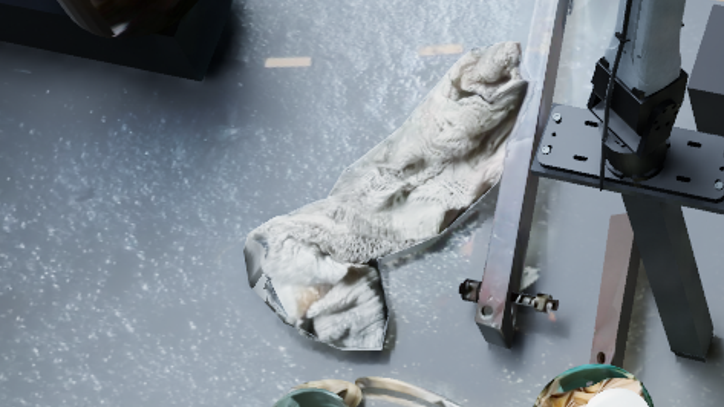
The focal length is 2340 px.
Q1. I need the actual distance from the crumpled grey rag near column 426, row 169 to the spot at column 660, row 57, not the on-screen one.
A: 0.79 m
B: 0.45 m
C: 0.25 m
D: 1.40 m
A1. A: 0.79 m

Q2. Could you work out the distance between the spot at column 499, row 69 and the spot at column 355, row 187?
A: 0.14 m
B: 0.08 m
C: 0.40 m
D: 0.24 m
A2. D: 0.24 m

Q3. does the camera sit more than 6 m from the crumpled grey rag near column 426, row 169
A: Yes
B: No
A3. B: No

